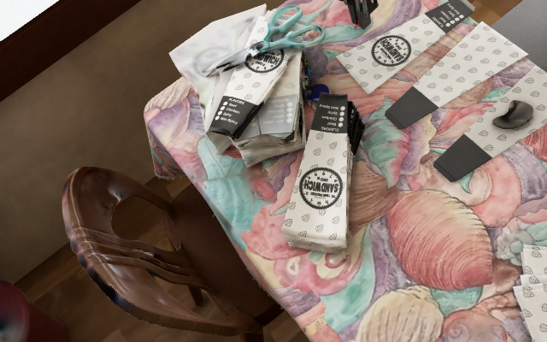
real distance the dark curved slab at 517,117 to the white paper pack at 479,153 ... 99 millimetres
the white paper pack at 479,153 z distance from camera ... 1113 millimetres
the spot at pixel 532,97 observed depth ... 1146 millimetres
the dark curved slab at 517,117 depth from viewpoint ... 1125 millimetres
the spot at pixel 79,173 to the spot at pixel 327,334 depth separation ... 176 millimetres
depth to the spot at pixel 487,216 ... 1057 millimetres
